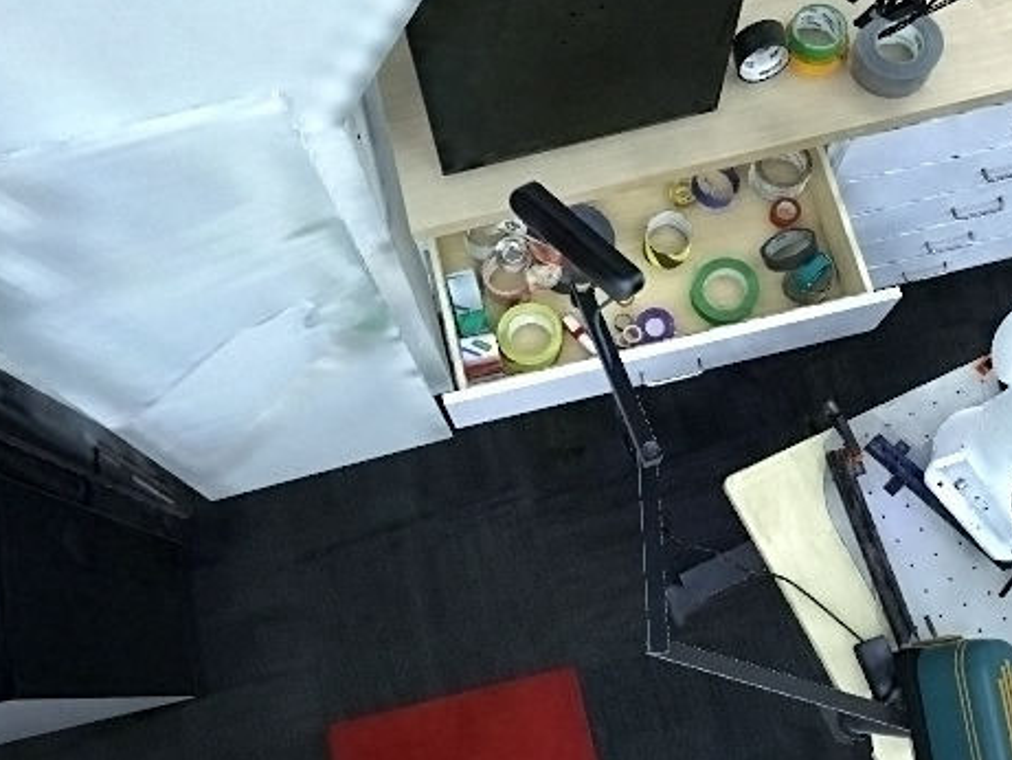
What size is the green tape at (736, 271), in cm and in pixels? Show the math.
Physical span ≈ 12.3 cm
Edges: (700, 316), (748, 268)
Apparent span = √((748 − 700)² + (316 − 268)²) = 68 px
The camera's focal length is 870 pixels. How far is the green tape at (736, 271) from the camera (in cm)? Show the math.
Distance from the camera = focal length × physical span ÷ apparent span = 870 × 12.3 ÷ 68 = 157.4 cm
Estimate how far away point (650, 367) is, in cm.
148.5
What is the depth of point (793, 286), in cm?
150.4
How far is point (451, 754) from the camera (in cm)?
208.6
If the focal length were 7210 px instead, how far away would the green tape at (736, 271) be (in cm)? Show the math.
Distance from the camera = focal length × physical span ÷ apparent span = 7210 × 12.3 ÷ 68 = 1304.2 cm
